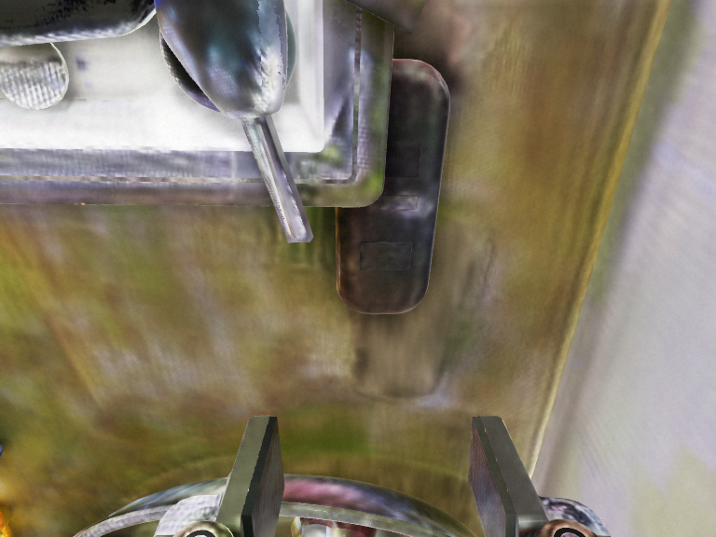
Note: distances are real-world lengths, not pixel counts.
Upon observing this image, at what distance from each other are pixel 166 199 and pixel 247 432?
0.244ft

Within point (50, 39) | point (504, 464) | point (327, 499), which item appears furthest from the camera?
point (327, 499)

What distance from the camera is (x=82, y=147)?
0.463ft

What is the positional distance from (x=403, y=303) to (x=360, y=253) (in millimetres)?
30

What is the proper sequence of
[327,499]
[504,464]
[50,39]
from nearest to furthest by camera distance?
1. [504,464]
2. [50,39]
3. [327,499]

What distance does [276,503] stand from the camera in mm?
121

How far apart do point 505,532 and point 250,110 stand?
0.375 feet

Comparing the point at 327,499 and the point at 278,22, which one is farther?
the point at 327,499

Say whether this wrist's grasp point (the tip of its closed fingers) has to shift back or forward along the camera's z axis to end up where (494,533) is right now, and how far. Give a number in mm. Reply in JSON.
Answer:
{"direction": "back", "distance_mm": 28}

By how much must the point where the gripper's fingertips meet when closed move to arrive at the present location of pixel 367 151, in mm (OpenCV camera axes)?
(-2, -81, 7)

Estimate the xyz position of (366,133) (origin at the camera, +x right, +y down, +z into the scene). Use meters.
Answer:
(0.003, -0.038, 0.140)

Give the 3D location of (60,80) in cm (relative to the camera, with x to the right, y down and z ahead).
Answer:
(-8.7, -5.5, 14.3)

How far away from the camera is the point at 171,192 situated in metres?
0.15

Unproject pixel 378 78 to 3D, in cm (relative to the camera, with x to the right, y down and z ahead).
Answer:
(0.6, -5.0, 13.1)

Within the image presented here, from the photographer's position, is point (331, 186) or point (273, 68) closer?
point (273, 68)

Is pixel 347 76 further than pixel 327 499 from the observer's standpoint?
No

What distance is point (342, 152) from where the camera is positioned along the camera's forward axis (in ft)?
0.47

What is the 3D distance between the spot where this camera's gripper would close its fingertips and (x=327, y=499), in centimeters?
10.4

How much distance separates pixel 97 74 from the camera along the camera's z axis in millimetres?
149

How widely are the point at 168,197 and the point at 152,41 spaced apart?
0.148ft

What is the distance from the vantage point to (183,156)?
14.3cm

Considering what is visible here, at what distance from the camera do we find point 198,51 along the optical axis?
124 millimetres

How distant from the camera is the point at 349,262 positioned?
0.593 feet

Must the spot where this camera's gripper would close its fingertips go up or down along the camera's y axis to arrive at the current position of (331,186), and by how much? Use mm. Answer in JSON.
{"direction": "up", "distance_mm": 72}

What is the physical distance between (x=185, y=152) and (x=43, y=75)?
0.156 feet

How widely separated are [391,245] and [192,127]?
0.08m

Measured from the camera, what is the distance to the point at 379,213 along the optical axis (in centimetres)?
16.9
